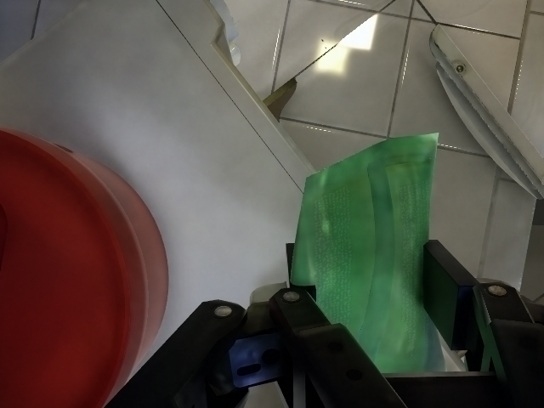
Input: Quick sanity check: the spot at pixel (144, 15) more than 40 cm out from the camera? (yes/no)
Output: No.
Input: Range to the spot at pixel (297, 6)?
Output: It's about 41.5 cm away.
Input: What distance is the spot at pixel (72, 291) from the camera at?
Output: Looks like 15.2 cm.
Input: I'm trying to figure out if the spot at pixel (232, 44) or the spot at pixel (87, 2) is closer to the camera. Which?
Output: The spot at pixel (87, 2).
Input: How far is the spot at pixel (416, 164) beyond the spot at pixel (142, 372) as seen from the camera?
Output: The spot at pixel (416, 164) is farther by 6.9 cm.
